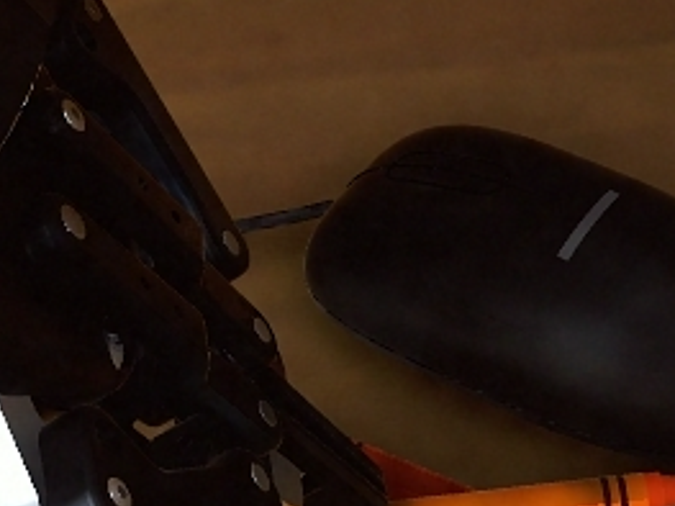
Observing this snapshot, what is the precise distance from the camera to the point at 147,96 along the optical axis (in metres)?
0.411

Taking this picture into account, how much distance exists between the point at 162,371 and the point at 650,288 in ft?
0.396

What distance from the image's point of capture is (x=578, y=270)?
0.453 meters

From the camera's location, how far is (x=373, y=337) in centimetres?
47.6

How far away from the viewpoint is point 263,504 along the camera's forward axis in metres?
0.367

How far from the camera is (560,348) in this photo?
452 millimetres

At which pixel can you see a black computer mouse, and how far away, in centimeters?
[442, 281], 46.2 centimeters

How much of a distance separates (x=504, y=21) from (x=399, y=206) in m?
0.099

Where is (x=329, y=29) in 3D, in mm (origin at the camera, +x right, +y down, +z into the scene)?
(-2, -53, 555)

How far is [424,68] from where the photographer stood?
544mm

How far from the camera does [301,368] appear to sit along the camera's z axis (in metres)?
0.479

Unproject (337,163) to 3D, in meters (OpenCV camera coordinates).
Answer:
(0.000, -0.020, 0.522)

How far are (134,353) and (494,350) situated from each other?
11.4 cm

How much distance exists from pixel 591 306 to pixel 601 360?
0.035ft

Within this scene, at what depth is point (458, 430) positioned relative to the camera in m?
0.466
